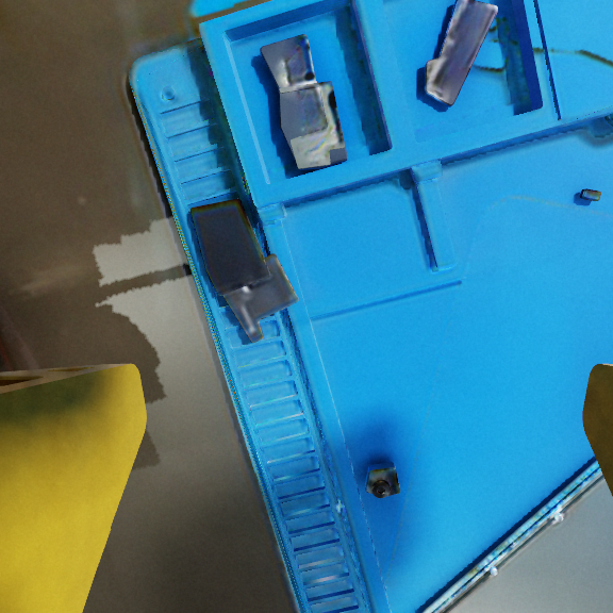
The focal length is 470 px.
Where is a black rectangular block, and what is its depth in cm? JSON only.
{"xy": [263, 283], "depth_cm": 13.5}
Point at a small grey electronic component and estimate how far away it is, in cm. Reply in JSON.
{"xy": [296, 87], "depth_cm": 12.3}
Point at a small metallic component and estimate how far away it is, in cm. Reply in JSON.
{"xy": [474, 20], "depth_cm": 12.1}
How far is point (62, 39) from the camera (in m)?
0.130
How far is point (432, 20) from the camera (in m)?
0.124
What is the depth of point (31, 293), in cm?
14.3
